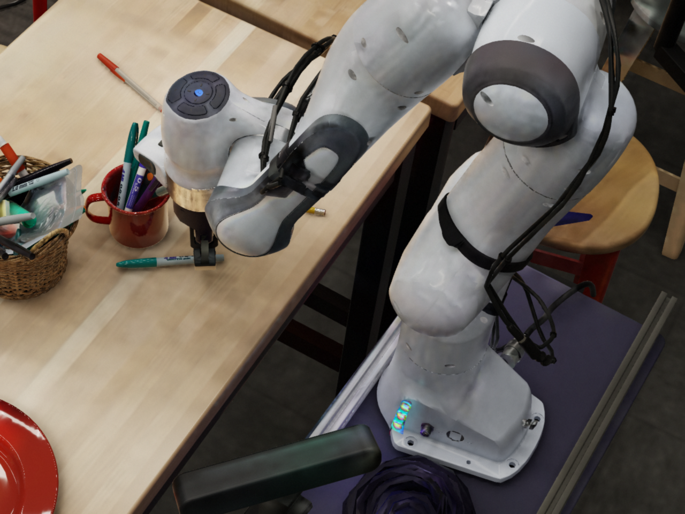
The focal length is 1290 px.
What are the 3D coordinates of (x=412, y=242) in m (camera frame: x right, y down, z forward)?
(0.077, -0.016, 1.403)

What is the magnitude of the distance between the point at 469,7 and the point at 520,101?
0.120 m

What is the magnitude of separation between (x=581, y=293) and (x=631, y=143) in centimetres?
67.1

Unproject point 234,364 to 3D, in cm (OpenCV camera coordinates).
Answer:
(-13.6, 13.6, 163.2)

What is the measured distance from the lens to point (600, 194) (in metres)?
2.366

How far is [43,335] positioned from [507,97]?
0.773m

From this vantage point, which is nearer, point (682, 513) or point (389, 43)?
point (389, 43)

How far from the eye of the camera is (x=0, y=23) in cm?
336.6

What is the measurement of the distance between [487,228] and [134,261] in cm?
56.2

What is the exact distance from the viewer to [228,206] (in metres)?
1.378

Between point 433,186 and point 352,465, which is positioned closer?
point 352,465

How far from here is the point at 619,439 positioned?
108.39 inches

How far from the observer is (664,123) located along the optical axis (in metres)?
3.353

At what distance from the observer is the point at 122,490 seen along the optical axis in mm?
1513

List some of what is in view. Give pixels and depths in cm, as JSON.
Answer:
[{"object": "pale blue marker", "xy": [22, 186], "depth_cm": 162.5}]

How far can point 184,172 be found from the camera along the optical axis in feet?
4.854

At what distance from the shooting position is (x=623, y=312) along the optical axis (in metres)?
2.963

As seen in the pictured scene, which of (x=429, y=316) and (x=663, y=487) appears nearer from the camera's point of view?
(x=429, y=316)
